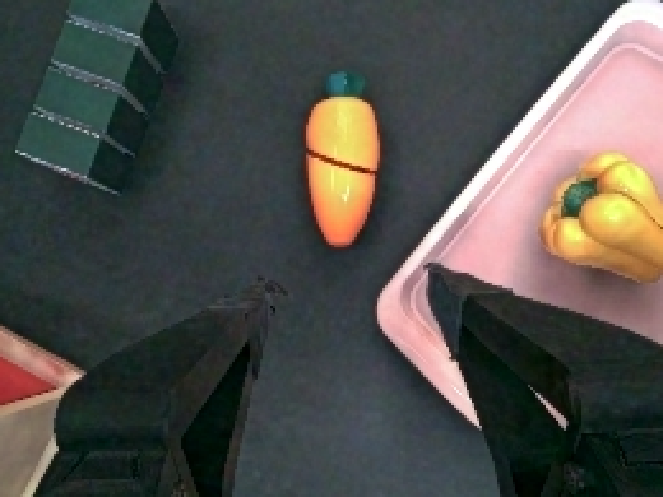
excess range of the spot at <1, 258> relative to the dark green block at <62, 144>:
3.4 centimeters.
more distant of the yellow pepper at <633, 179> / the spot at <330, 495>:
The spot at <330, 495>.
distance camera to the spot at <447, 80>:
25.9 centimeters.
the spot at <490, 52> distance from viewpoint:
26.1 centimeters.
